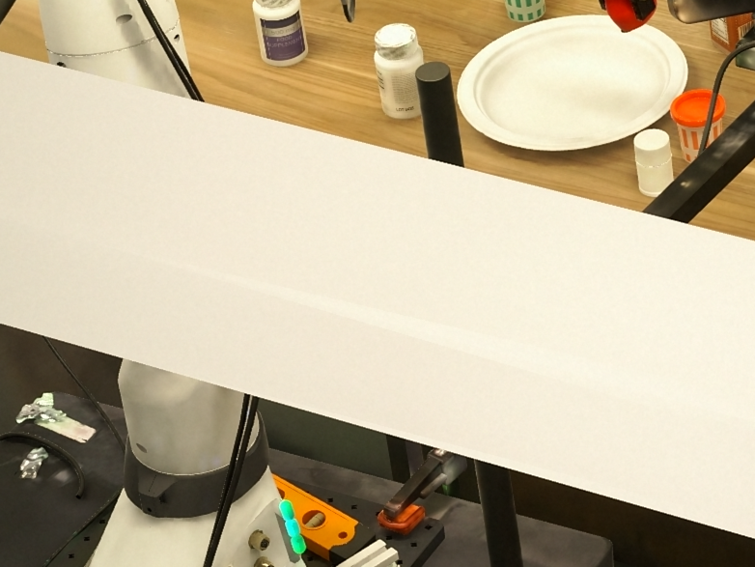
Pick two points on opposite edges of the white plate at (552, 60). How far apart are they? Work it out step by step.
Real size ≈ 21.9 cm
Edge pixels: (457, 96), (687, 68)
Size in pixels = √((687 − 457)² + (96 − 68)²) = 232 px
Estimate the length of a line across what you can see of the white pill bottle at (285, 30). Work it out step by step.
Real size ≈ 4.5 cm
Edge pixels: (257, 35), (304, 27)
Size in pixels = √((304 − 257)² + (35 − 27)²) = 48 px
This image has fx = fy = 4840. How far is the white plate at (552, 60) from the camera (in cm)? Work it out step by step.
Distance = focal length × real size ÷ size in pixels = 4840 × 21.9 ÷ 232 = 456.9 cm
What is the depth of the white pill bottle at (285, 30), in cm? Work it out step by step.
Distance = focal length × real size ÷ size in pixels = 4840 × 4.5 ÷ 48 = 453.8 cm
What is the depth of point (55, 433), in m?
4.433
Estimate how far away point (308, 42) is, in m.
4.720
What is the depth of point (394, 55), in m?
4.552
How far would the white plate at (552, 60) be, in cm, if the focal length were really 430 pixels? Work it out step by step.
Distance = focal length × real size ÷ size in pixels = 430 × 21.9 ÷ 232 = 40.6 cm
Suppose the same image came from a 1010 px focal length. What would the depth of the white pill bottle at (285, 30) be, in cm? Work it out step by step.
Distance = focal length × real size ÷ size in pixels = 1010 × 4.5 ÷ 48 = 94.7 cm
